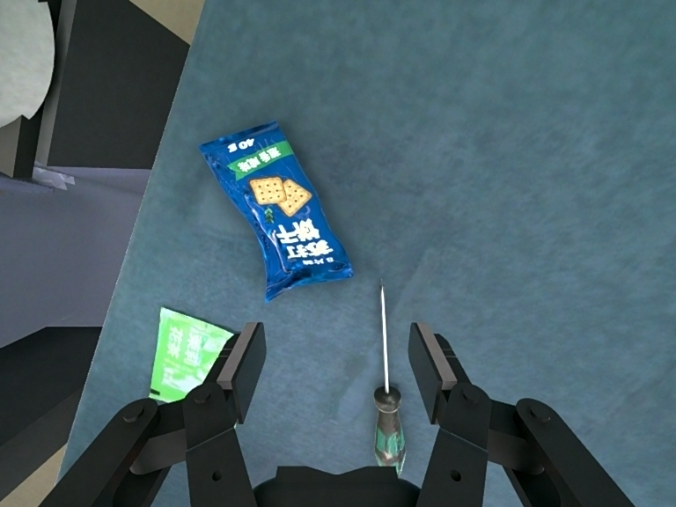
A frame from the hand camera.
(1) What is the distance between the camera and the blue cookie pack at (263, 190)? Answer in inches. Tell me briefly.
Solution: 6.8 inches.
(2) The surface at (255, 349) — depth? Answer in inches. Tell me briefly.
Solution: It's about 4.7 inches away.
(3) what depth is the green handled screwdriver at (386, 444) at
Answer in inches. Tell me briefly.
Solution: Approximately 9.0 inches.
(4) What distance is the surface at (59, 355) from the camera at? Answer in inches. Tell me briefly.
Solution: The depth is 17.4 inches.
